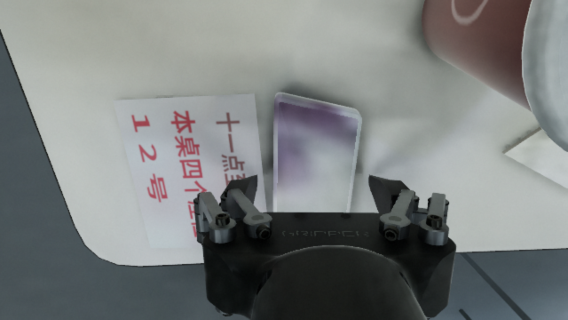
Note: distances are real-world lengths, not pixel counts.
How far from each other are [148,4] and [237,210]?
14.1cm

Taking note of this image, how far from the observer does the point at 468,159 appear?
0.23 meters

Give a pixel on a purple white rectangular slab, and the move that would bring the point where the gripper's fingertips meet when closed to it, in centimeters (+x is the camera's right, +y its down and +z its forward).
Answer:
(311, 185), offset (-0.1, 0.6, -1.3)

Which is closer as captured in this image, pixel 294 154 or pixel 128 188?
pixel 294 154

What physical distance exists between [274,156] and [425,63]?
0.11 meters

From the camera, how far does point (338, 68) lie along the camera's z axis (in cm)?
20.2

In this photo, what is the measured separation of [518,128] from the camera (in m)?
0.21

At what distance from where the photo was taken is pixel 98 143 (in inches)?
9.09

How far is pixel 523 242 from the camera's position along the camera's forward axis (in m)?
0.25

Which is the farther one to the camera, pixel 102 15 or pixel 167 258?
pixel 167 258

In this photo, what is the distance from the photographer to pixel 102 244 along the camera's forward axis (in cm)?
27.1

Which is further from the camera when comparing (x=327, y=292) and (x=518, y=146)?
(x=518, y=146)

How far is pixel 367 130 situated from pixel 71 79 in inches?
7.99

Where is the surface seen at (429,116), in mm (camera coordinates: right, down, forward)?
(98, -29, 213)

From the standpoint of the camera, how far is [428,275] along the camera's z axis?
4.03 inches

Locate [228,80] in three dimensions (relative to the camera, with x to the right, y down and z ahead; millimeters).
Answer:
(-36, -52, 208)

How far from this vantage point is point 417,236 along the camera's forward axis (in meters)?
0.12

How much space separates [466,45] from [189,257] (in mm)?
249
